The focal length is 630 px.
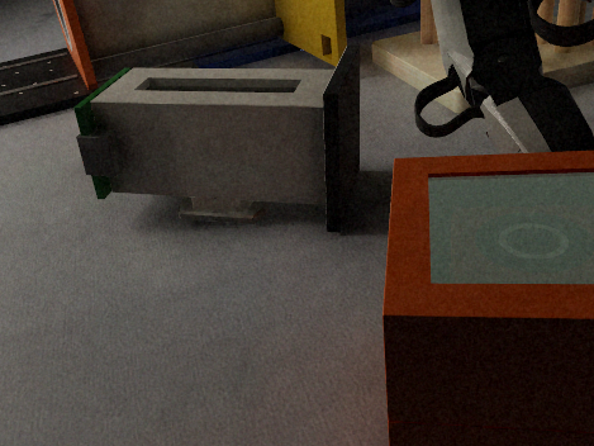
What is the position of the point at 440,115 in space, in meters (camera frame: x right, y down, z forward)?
(0.069, -0.052, 0.311)

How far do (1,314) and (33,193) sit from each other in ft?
0.313

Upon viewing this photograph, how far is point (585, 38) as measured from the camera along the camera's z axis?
6.15 inches

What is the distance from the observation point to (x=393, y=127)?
0.306 meters

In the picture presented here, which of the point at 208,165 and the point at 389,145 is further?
the point at 389,145

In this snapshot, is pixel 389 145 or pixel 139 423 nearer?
pixel 139 423

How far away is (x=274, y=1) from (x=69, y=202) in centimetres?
22.3

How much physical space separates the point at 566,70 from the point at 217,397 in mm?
244

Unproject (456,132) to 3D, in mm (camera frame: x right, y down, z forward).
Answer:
(72, -41, 292)

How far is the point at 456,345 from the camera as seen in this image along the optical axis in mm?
106

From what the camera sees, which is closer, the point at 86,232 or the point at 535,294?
the point at 535,294

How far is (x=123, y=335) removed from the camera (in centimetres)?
19.3

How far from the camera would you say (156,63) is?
40.5cm

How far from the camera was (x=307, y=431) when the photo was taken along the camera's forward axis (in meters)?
0.153

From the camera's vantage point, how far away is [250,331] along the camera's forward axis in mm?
188

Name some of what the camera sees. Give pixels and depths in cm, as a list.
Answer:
- slotted box (158,142): 23.3 cm

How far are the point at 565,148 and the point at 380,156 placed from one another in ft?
0.421

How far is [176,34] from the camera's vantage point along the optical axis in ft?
1.356
